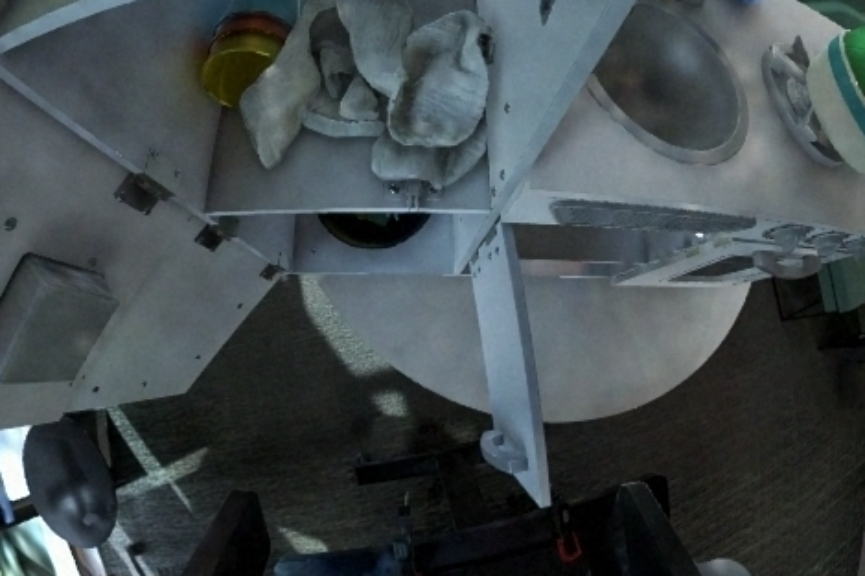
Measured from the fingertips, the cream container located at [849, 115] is 40 cm away.
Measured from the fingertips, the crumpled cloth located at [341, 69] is 31 cm away.
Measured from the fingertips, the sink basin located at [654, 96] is 39 cm away.
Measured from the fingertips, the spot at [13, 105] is 24 cm away.
